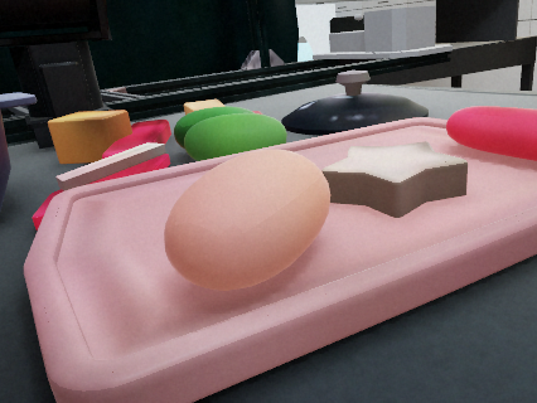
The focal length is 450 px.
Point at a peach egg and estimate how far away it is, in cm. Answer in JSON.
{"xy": [228, 214], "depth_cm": 10.1}
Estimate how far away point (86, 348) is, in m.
0.10
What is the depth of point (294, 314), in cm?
10.1
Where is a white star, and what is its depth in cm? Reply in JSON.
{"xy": [381, 170], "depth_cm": 16.0}
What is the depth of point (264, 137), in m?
0.25
